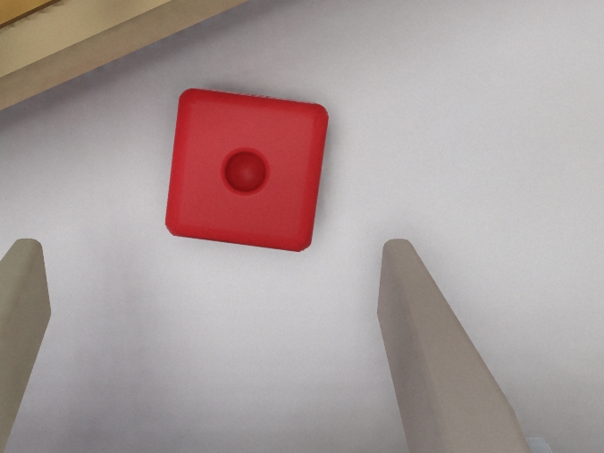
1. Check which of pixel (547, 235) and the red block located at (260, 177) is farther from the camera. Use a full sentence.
Of pixel (547, 235) and the red block located at (260, 177), the more remote from the camera is pixel (547, 235).
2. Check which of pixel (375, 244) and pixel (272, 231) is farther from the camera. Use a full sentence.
Of pixel (375, 244) and pixel (272, 231), the more remote from the camera is pixel (375, 244).
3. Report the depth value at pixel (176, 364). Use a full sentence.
In this image, the depth of pixel (176, 364) is roughly 8.6 inches.
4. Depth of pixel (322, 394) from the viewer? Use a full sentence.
The photo places pixel (322, 394) at a depth of 8.7 inches.
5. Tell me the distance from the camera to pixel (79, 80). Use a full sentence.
Looking through the camera, pixel (79, 80) is about 8.1 inches away.
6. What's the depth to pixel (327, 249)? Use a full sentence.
The depth of pixel (327, 249) is 8.5 inches.
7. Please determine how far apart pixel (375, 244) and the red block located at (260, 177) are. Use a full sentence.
The real-world distance between pixel (375, 244) and the red block located at (260, 177) is approximately 1.9 inches.
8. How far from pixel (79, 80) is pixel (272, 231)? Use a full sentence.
From pixel (272, 231) to pixel (79, 80) it is 2.7 inches.
